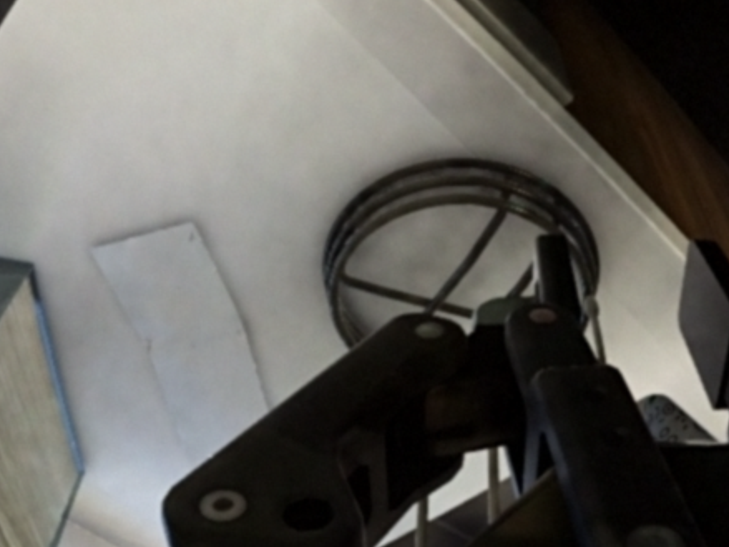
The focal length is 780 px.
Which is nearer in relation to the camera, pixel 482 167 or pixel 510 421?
pixel 510 421

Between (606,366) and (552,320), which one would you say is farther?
(552,320)

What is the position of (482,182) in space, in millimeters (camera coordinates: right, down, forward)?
(63, -49, 416)

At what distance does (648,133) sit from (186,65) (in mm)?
514

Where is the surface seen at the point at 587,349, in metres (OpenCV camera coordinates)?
(0.033, 0.011, 0.113)

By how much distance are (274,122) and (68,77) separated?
12.6 centimetres

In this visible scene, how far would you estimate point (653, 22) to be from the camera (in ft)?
3.907

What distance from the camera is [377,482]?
0.109 metres

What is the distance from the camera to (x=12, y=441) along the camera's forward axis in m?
0.508

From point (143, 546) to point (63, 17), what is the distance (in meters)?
0.521

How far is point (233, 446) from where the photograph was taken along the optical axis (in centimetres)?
9.5

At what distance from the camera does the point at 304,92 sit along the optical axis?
0.415 meters

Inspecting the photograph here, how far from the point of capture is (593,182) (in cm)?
42.9

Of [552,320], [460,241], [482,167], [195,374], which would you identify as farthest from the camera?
[195,374]

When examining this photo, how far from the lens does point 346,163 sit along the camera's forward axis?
1.444 feet

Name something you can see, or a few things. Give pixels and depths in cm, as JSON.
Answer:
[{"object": "black wire paper towel holder", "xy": [331, 263], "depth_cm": 45.9}, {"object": "white napkin", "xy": [215, 396], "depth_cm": 56.9}]

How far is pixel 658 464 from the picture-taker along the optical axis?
0.266 feet

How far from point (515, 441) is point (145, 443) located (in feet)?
1.788
